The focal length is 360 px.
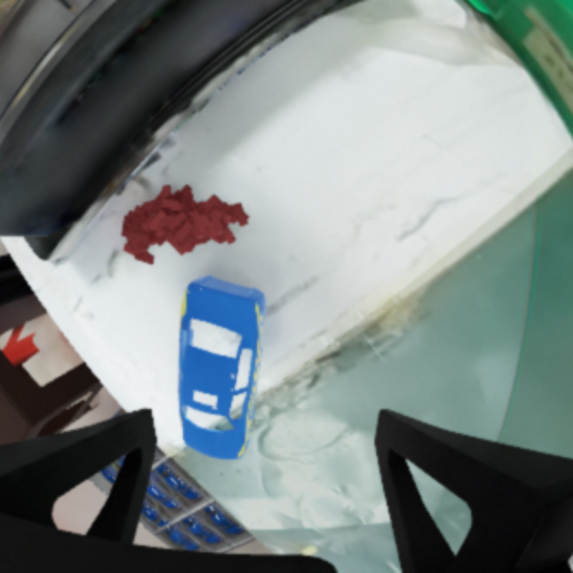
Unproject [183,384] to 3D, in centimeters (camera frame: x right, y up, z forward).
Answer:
(-6.1, -5.7, 20.2)

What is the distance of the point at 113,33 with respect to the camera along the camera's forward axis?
11.9 centimetres

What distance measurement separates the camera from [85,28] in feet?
0.363

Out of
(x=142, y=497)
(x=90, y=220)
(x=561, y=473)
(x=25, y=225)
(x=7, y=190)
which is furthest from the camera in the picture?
(x=90, y=220)

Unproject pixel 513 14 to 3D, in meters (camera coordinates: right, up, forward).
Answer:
(0.135, 0.167, 0.144)

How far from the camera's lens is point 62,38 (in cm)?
11.1

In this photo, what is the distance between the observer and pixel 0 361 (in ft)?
2.128

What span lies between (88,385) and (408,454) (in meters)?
0.950

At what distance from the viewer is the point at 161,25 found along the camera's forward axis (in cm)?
13.3

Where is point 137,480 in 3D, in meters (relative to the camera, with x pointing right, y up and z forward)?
(-0.044, -0.057, 0.089)

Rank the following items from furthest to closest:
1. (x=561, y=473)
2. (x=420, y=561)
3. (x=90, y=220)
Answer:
(x=90, y=220) → (x=420, y=561) → (x=561, y=473)

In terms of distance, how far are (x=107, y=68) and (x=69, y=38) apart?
2.5 cm

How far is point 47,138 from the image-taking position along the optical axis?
0.143m

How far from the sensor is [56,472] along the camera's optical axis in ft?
0.174

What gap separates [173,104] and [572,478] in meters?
0.232

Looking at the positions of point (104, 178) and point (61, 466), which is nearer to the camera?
point (61, 466)

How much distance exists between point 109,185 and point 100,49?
0.097 meters

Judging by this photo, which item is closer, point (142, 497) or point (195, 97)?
point (142, 497)

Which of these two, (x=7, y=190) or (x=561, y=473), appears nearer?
(x=561, y=473)

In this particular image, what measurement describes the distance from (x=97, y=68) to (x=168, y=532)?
1034 millimetres

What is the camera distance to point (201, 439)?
223mm

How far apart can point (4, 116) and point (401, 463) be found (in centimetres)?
21.5

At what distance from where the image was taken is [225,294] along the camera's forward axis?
0.199 meters
